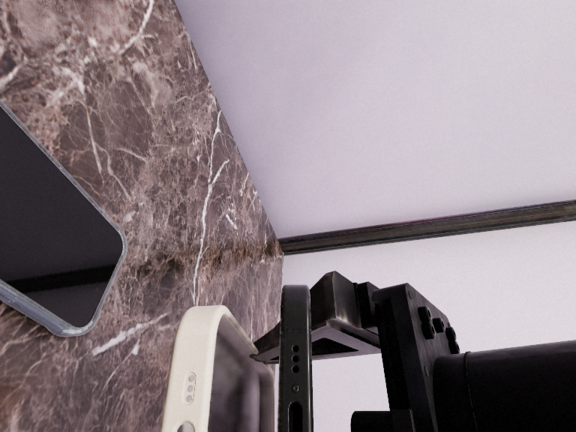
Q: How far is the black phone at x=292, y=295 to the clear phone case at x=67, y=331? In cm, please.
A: The straight-line distance between the black phone at x=292, y=295 and the clear phone case at x=67, y=331 is 16.1 centimeters.
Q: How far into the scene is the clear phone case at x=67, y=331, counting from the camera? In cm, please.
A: The z-distance from the camera to the clear phone case at x=67, y=331 is 18.8 centimeters.
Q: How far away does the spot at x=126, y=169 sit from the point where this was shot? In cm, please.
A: Along the camera's viewing axis, the spot at x=126, y=169 is 27.5 centimeters out.
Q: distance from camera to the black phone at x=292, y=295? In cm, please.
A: Looking through the camera, the black phone at x=292, y=295 is about 9.0 centimeters away.
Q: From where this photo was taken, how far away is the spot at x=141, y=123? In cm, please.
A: The camera is separated from the spot at x=141, y=123 by 30.3 centimeters.
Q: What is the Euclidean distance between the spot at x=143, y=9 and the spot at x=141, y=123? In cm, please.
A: The 3D distance between the spot at x=143, y=9 and the spot at x=141, y=123 comes to 12.2 centimeters.
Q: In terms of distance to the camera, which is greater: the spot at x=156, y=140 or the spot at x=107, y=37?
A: Looking at the spot at x=156, y=140 and the spot at x=107, y=37, the one further back is the spot at x=156, y=140.
